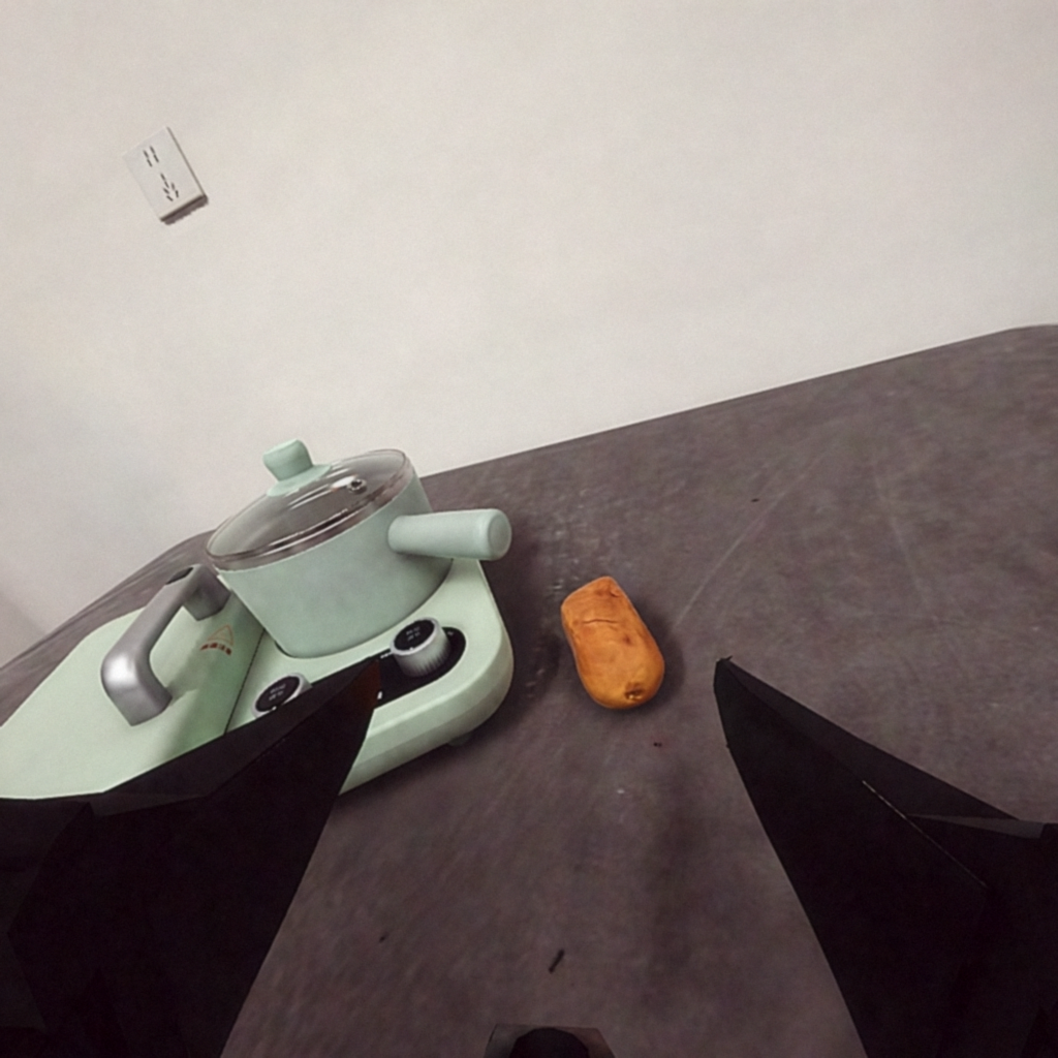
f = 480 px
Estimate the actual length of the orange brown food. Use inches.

3.3

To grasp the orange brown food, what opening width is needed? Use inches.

1.8

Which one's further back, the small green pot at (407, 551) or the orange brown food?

small green pot

